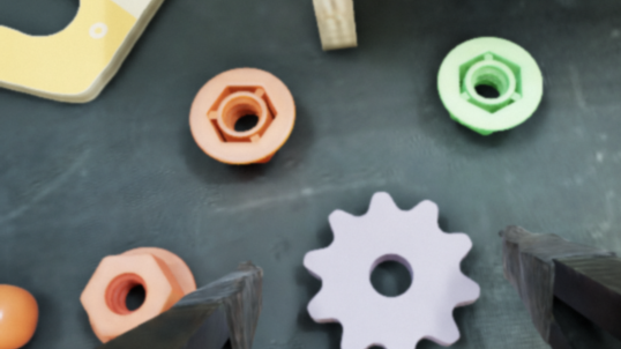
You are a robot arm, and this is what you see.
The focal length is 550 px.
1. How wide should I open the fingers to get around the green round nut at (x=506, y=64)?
3.4 centimeters.
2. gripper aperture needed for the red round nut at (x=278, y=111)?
3.4 centimeters.
